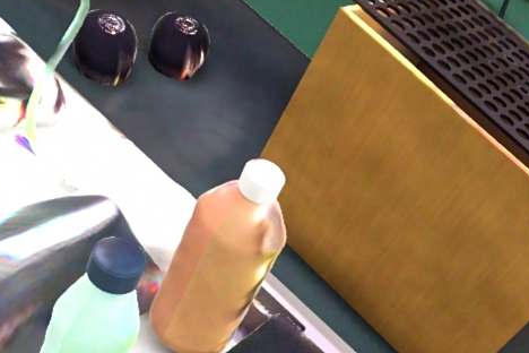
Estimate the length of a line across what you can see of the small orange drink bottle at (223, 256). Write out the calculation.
Physical size ≈ 6.5 cm
Edges: (181, 238), (266, 276)
Size in the image = √((266 − 181)² + (276 − 238)²) = 93 px
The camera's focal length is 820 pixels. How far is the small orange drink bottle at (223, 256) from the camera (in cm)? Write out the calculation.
Depth = focal length × physical size ÷ size in the image = 820 × 6.5 ÷ 93 = 57.3 cm
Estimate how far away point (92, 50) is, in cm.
85.7
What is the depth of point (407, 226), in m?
0.753
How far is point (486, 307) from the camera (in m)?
0.739
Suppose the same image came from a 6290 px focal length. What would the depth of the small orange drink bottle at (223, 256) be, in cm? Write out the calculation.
Depth = focal length × physical size ÷ size in the image = 6290 × 6.5 ÷ 93 = 439.6 cm
